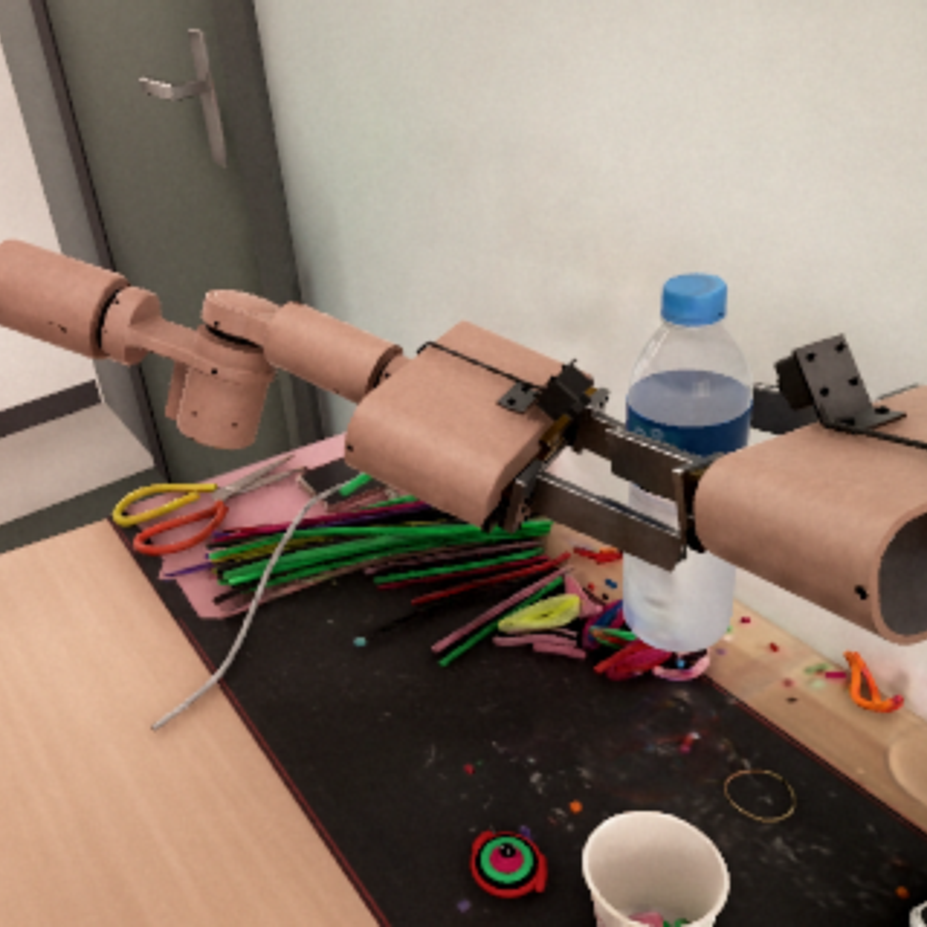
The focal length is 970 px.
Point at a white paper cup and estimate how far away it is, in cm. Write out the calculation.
Pixel: (673, 864)
Opposite edges: (582, 869), (727, 869)
Size in pixels = 727 - 582 = 145 px
True size ≈ 7.0 cm
Distance from the camera = focal length · true size / size in pixels = 970 · 7.0 / 145 = 46.8 cm
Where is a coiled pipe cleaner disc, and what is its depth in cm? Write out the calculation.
Pixel: (511, 867)
Opposite edges: (469, 864), (547, 864)
Size in pixels = 547 - 469 = 78 px
True size ≈ 4.5 cm
Distance from the camera = focal length · true size / size in pixels = 970 · 4.5 / 78 = 56.0 cm
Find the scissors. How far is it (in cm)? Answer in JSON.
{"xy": [236, 488], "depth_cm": 97.1}
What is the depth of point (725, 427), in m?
0.490
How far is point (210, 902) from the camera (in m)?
0.586
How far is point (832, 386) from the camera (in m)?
0.419
